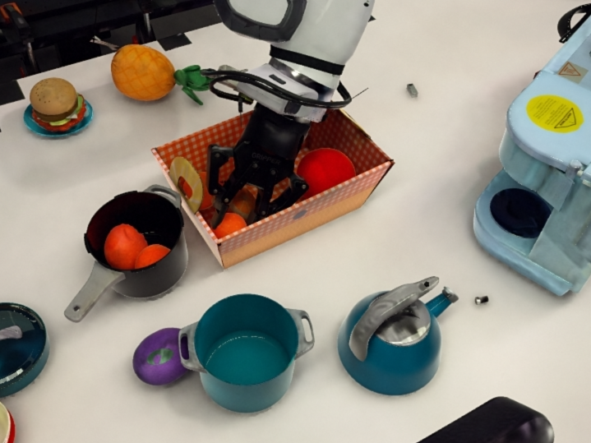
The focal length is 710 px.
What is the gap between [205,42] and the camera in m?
1.230

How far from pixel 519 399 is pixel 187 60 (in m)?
0.746

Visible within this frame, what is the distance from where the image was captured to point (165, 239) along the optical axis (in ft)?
3.069

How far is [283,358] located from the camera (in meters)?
0.848

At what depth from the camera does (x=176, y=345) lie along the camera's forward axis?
30.90 inches

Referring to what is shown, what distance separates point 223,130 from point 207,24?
1.690 m

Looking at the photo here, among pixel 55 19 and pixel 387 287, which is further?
pixel 55 19

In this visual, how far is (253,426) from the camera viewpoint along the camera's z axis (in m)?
0.794

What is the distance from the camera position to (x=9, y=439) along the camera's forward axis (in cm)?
75.9

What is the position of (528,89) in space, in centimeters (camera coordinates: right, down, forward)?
(28.3, -16.0, 86.5)

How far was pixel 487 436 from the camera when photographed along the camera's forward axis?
1.192ft

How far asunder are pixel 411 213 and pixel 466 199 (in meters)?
0.089

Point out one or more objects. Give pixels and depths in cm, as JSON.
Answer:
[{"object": "orange plush fruit", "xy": [143, 80], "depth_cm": 106.7}, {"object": "toy hamburger", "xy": [49, 95], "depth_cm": 102.6}, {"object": "teal kettle", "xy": [363, 366], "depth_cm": 80.9}, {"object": "teal pot", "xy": [232, 336], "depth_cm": 86.2}, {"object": "black saucepan", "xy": [135, 283], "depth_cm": 84.5}]

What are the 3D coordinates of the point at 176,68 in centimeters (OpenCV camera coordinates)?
(-19.7, -25.3, 118.1)

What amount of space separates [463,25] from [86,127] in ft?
2.281

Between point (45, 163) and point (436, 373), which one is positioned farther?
point (45, 163)

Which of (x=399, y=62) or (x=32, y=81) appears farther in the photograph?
(x=399, y=62)

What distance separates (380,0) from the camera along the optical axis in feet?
4.394
